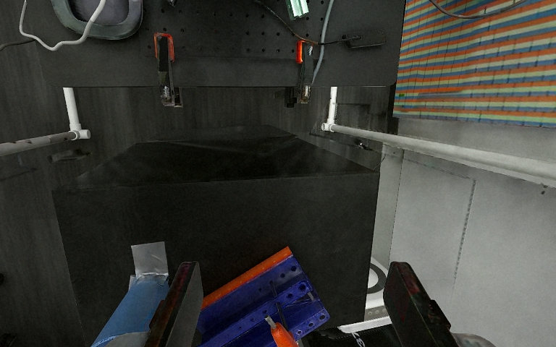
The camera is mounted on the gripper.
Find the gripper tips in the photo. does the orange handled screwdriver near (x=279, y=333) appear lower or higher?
lower
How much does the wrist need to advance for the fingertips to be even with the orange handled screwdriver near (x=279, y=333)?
roughly 9.8 cm
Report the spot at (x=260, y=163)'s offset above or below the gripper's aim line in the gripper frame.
down: 13.5 cm
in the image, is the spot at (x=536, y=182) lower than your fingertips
no
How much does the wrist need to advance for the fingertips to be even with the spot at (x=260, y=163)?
roughly 40.0 cm
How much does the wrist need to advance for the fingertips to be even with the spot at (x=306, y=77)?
roughly 38.0 cm
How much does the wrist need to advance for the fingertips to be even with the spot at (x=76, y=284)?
roughly 20.0 cm
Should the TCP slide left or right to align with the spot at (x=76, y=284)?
left
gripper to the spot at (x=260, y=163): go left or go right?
left
